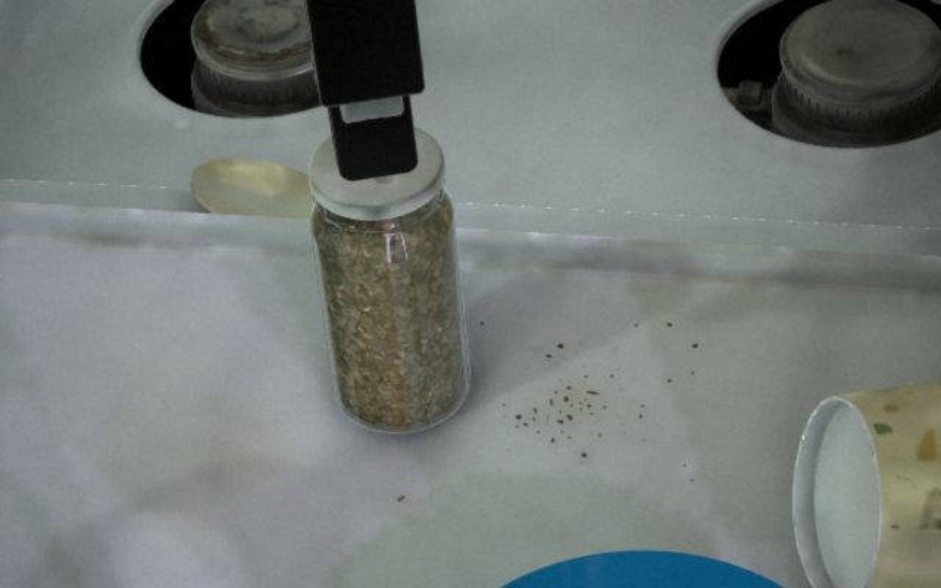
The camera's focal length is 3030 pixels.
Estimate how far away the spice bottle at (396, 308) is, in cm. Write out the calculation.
Physical span ≈ 4.2 cm
Opposite edges: (323, 318), (462, 301)
Apparent span = √((462 - 323)² + (318 - 301)²) = 140 px
Depth = focal length × physical span / apparent span = 3030 × 4.2 / 140 = 90.9 cm
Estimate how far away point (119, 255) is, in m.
0.989
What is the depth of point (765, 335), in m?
0.939
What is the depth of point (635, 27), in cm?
117.5
